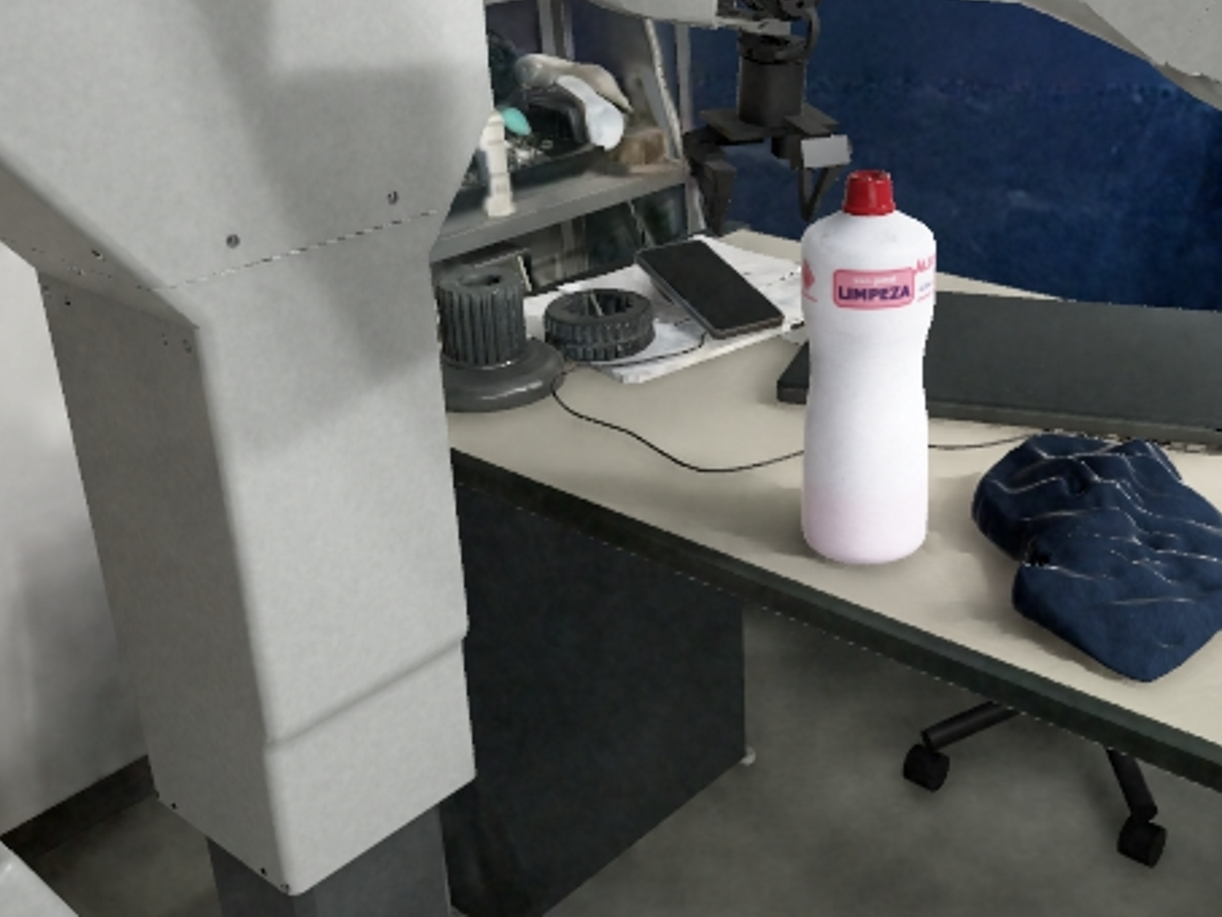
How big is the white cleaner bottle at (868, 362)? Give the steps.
Real size ~ 22.5 cm
Edges: (868, 219), (868, 563)
Apparent size = 563 - 219 = 344 px
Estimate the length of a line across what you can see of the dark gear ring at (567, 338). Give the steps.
Real size ~ 9.4 cm
Edges: (544, 324), (652, 324)
Apparent size = 652 - 544 = 108 px
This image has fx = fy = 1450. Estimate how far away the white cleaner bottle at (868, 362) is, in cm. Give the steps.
Depth = focal length * real size / apparent size = 1450 * 22.5 / 344 = 94.8 cm
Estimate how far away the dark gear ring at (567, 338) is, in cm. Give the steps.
Depth = focal length * real size / apparent size = 1450 * 9.4 / 108 = 126.2 cm
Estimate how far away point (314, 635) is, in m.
0.866
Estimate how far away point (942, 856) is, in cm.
175.2
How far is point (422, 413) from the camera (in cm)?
89.2
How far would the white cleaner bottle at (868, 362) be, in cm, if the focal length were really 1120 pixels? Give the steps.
Depth = focal length * real size / apparent size = 1120 * 22.5 / 344 = 73.3 cm
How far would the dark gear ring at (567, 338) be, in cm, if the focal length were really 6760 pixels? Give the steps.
Depth = focal length * real size / apparent size = 6760 * 9.4 / 108 = 588.4 cm
